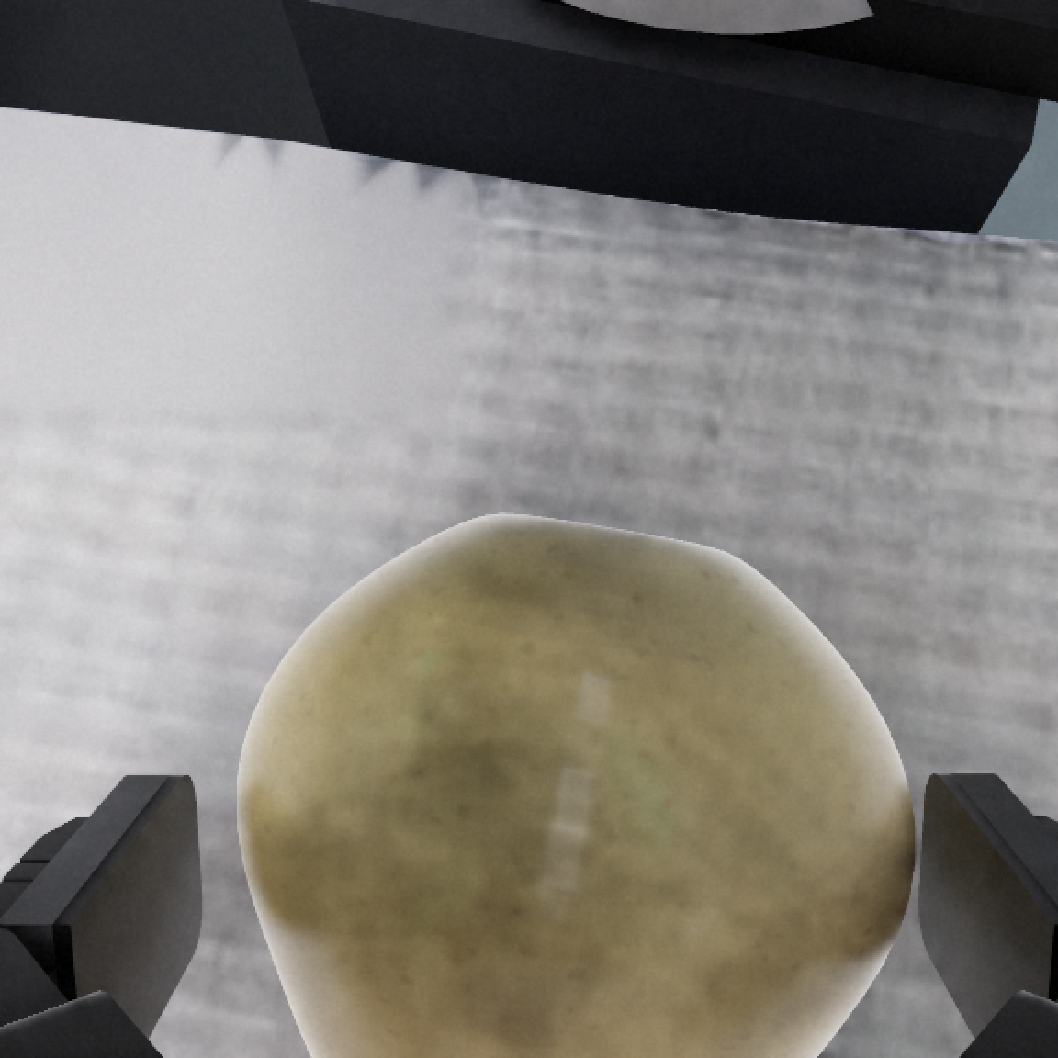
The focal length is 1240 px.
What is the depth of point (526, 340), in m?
0.209
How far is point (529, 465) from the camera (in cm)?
20.3
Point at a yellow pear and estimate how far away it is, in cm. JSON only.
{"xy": [562, 733], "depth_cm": 11.5}
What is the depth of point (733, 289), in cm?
21.1
